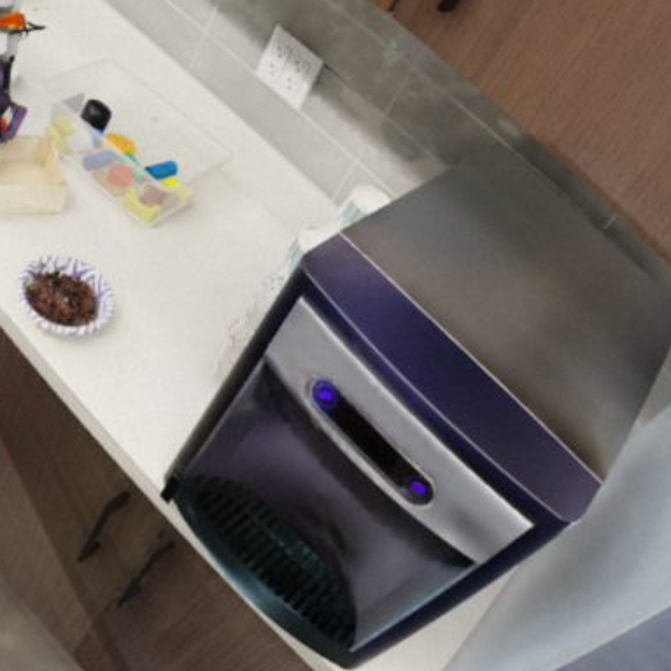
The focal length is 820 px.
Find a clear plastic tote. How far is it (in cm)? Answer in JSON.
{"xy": [95, 81], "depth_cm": 151.0}
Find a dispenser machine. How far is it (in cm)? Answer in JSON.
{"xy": [442, 419], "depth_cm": 72.7}
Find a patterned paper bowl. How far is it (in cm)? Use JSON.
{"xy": [88, 279], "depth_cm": 123.9}
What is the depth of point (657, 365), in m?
0.93
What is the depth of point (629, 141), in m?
0.78
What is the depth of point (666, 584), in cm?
62.8
